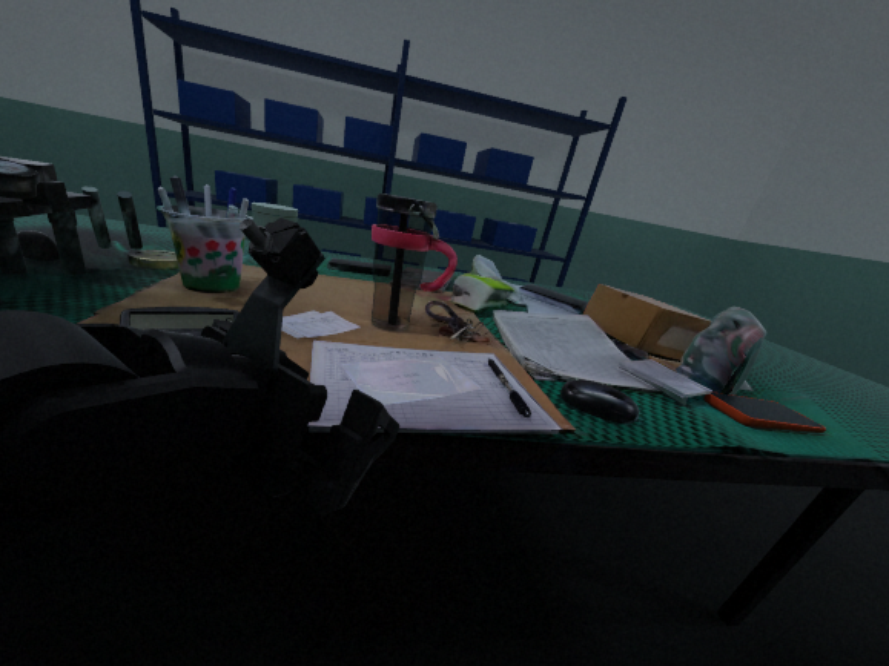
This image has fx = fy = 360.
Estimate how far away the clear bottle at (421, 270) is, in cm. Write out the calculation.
Physical span ≈ 12.8 cm
Edges: (373, 270), (454, 270)
Span in the image = 454 − 373 = 81 px
Distance = focal length × physical span / span in the image = 360 × 12.8 / 81 = 56.9 cm
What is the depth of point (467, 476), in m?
1.46
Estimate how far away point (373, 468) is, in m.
1.41
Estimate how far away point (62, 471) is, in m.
0.12
